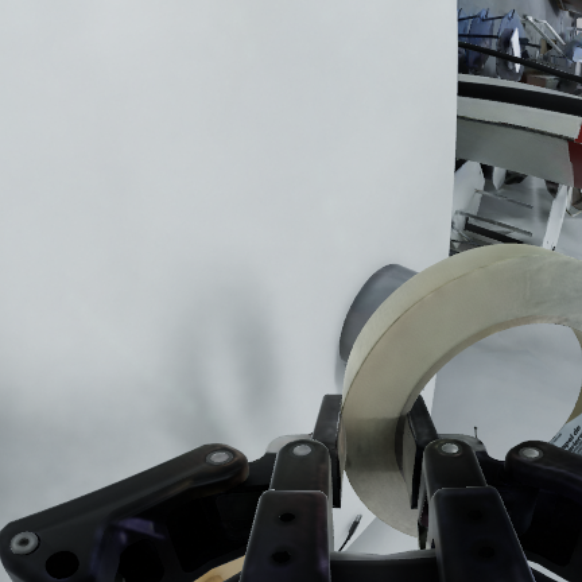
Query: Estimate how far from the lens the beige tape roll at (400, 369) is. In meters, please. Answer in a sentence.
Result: From the lens, the beige tape roll at (400, 369) is about 0.103 m away.
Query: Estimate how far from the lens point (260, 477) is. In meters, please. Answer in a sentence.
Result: From the lens, point (260, 477) is about 0.081 m away.
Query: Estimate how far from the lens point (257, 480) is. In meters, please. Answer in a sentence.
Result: From the lens, point (257, 480) is about 0.080 m away.
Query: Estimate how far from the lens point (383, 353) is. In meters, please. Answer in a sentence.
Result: From the lens, point (383, 353) is about 0.103 m away.
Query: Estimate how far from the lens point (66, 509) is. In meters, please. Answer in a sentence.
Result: From the lens, point (66, 509) is about 0.056 m away.
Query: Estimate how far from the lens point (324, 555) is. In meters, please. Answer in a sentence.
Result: From the lens, point (324, 555) is about 0.045 m away.
